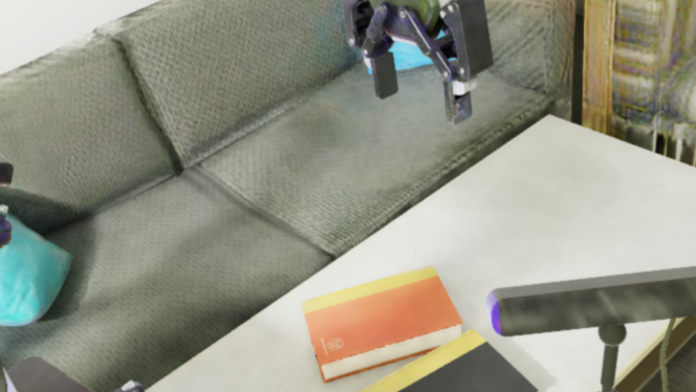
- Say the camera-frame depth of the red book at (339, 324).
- 4ft
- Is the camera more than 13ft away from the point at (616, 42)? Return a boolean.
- false
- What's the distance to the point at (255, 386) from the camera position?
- 4ft
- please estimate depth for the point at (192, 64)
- 6ft
